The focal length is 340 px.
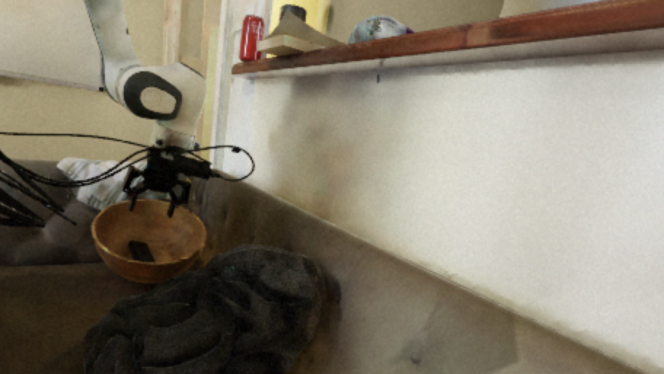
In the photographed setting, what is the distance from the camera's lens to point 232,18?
4.313 ft

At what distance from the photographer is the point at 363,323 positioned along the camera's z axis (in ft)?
1.607

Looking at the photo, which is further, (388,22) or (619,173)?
(388,22)

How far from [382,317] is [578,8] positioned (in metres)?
0.418

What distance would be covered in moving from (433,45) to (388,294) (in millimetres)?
372

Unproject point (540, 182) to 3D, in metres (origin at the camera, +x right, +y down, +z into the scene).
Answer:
(0.274, 0.003, 0.519)

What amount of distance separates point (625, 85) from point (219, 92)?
1.220 m

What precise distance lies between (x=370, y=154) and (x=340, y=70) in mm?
207

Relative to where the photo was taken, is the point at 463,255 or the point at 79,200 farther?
the point at 79,200

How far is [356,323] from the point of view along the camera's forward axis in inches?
19.64

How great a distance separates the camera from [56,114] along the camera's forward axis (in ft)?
5.357

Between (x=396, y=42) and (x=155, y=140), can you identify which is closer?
(x=396, y=42)

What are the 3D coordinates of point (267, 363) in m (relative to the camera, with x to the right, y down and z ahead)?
(-0.097, 0.259, 0.460)

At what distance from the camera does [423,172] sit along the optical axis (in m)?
0.659

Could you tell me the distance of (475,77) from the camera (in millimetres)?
603

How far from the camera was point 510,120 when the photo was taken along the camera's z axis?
55.8cm

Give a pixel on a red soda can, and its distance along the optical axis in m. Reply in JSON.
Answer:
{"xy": [251, 35], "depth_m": 1.046}

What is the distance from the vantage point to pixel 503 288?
1.768ft
